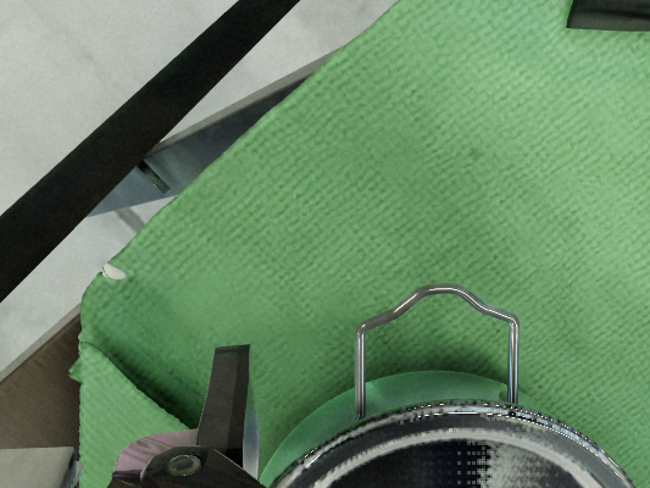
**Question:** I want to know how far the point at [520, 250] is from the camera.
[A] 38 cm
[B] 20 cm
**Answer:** B

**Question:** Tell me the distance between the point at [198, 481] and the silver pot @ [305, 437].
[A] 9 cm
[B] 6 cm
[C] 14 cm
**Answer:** A

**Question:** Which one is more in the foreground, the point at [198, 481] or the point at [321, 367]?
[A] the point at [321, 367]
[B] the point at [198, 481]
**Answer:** B

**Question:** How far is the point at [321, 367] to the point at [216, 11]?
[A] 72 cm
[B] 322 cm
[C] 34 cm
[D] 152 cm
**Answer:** A

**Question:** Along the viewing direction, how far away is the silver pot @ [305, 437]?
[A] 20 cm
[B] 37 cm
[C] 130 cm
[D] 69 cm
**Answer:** A

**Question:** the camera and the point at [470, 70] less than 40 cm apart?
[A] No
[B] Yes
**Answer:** B

